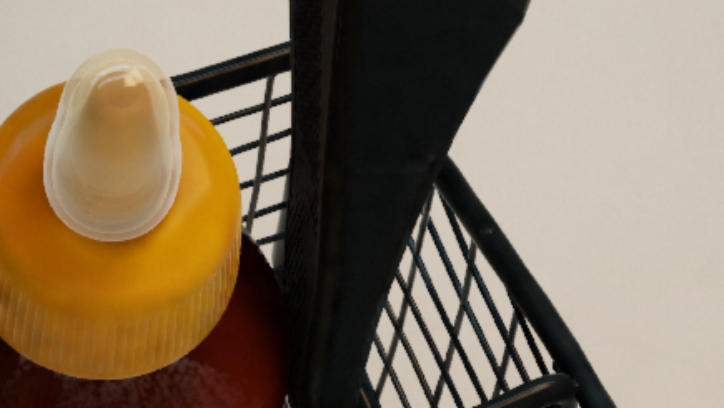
| camera range to pixel <147, 337> | 0.52 metres |
| camera range to pixel <273, 35> | 0.73 metres |
| camera range to pixel <137, 352> | 0.52 metres |
| camera range to pixel <50, 15> | 0.73 metres |
| camera range to pixel <629, 373> | 0.72 metres |
| camera range to pixel <84, 247> | 0.51 metres |
| distance camera to pixel <686, 82> | 0.74 metres |
